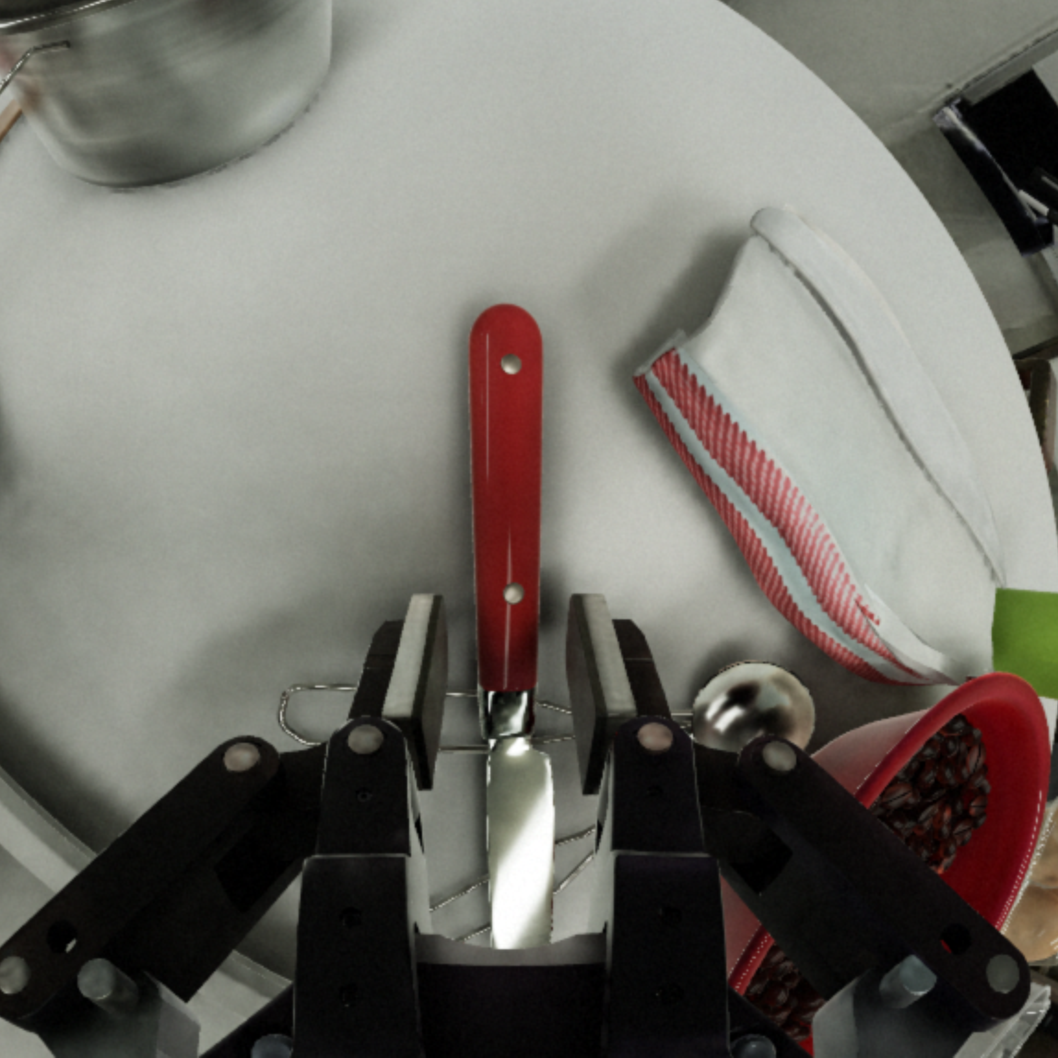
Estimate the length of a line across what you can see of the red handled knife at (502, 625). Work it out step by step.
Physical span ≈ 1.4 cm
Edge pixels: (475, 626), (538, 625)
Span in the image = √((538 − 475)² + (626 − 625)²) = 63 px
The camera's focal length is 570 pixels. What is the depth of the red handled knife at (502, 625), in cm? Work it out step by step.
Depth = focal length × physical span ÷ span in the image = 570 × 1.4 ÷ 63 = 12.7 cm
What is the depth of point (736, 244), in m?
0.154
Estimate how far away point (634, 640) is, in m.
0.107
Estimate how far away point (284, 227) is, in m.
0.121
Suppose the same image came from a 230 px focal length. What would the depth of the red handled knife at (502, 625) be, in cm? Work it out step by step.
Depth = focal length × physical span ÷ span in the image = 230 × 1.4 ÷ 63 = 5.1 cm
